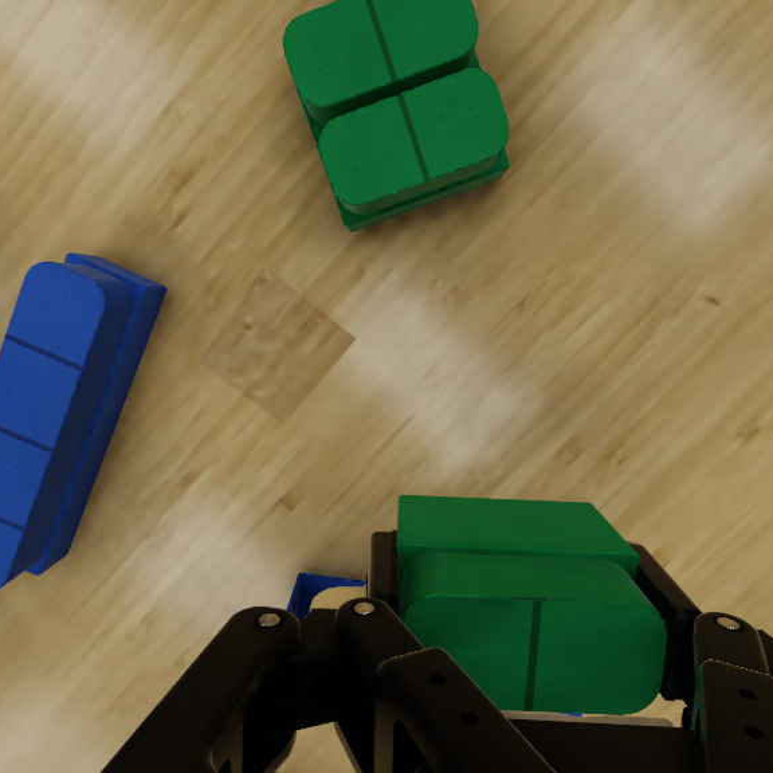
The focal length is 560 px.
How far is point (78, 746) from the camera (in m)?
0.259
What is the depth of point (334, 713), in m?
0.110
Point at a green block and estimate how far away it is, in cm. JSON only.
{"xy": [460, 121], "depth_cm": 17.7}
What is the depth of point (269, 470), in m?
0.237
